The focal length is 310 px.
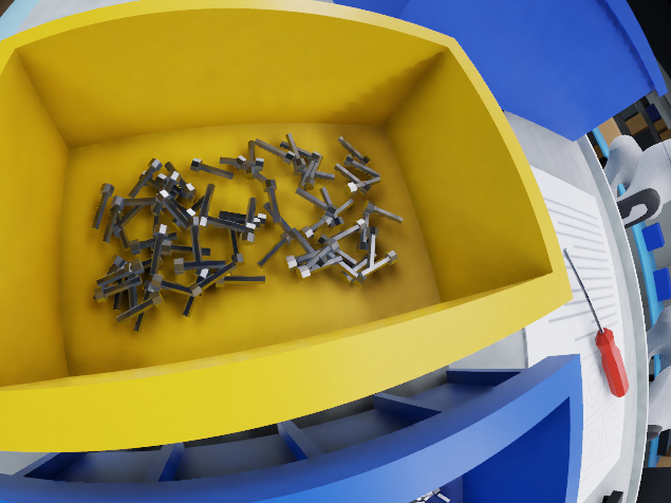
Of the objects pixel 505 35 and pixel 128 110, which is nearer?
pixel 128 110

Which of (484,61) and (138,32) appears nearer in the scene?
(138,32)

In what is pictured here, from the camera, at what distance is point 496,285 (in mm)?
103

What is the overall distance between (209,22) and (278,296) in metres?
0.10

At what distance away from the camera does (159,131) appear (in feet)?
0.36

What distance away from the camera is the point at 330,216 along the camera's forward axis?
117 millimetres

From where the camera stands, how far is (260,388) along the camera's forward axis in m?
0.04

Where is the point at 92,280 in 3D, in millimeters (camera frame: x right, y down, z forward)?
(-86, 9, 84)

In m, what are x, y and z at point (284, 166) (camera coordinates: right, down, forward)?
(-0.021, -0.036, 0.125)

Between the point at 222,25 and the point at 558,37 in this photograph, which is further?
the point at 558,37

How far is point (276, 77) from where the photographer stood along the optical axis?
0.338ft

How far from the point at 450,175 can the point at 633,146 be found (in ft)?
3.02

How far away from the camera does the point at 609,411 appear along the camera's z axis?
179mm

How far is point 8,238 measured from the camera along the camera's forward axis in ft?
0.16

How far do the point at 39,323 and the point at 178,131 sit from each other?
0.305 ft

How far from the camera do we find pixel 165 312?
3.61 inches

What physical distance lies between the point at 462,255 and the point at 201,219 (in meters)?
0.10
